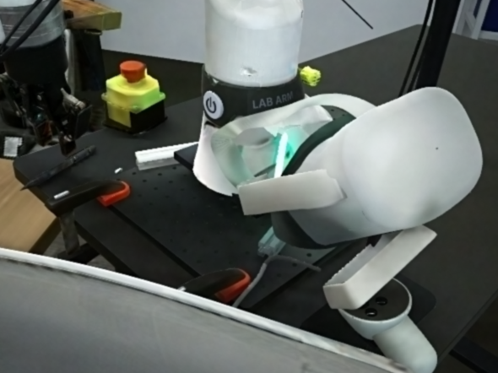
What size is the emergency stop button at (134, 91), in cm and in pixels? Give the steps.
Real span ≈ 12.0 cm
Opposite edges: (134, 60), (134, 135)
Span in the image = 135 - 60 = 75 px
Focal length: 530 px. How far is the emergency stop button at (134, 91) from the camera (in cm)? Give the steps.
Distance from the camera = focal length * real span / span in the image = 530 * 12.0 / 75 = 84.8 cm
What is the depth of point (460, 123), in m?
0.462
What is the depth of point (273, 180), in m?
0.451
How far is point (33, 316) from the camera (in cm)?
30.4
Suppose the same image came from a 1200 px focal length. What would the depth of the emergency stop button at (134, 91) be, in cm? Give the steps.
Distance from the camera = focal length * real span / span in the image = 1200 * 12.0 / 75 = 192.0 cm
